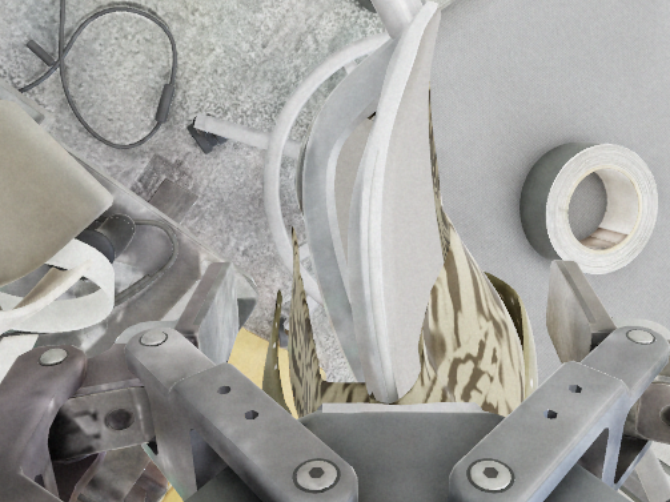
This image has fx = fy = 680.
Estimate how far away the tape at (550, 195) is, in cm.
64.1
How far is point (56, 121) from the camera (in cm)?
123.6
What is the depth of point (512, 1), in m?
0.619
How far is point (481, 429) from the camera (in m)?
0.119
